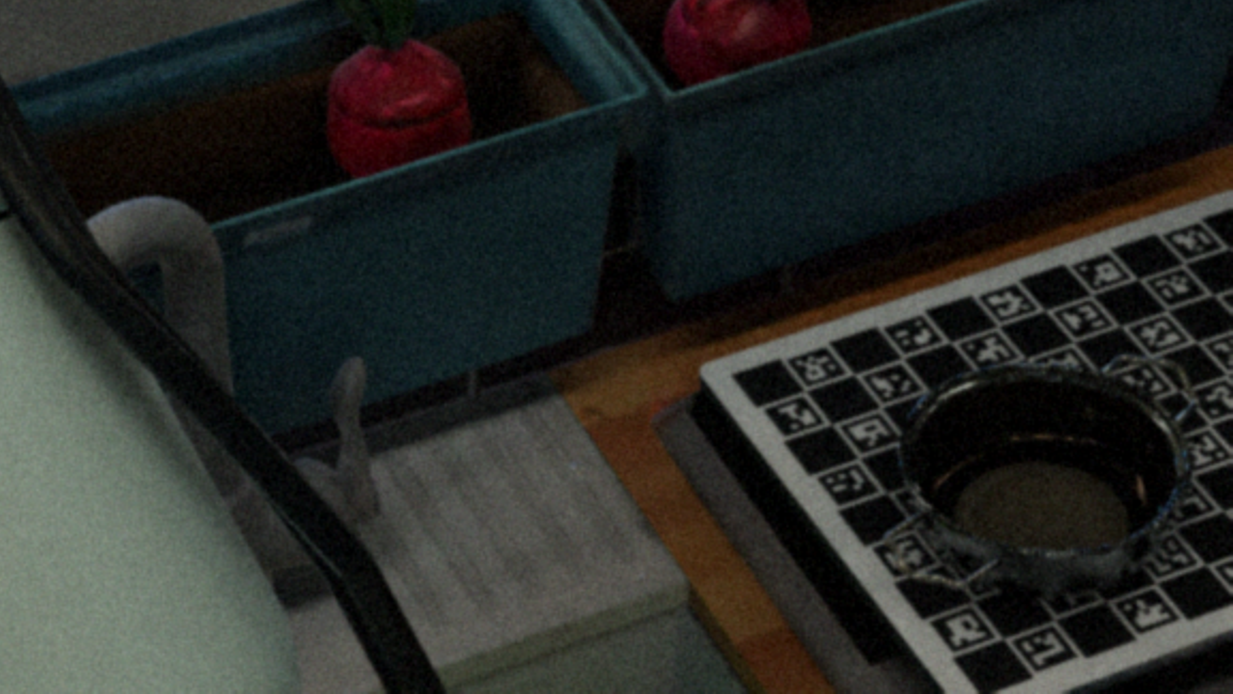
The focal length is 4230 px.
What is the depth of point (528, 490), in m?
1.541
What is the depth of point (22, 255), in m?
0.566
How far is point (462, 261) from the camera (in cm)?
147.7
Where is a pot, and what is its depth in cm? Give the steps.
Pixel: (981, 472)
Edges: (897, 455), (1189, 488)
Apparent span = √((1189 - 897)² + (488 - 455)²) = 294 px
Real span ≈ 10.0 cm
Depth = focal length · real span / apparent span = 4230 · 10.0 / 294 = 143.9 cm
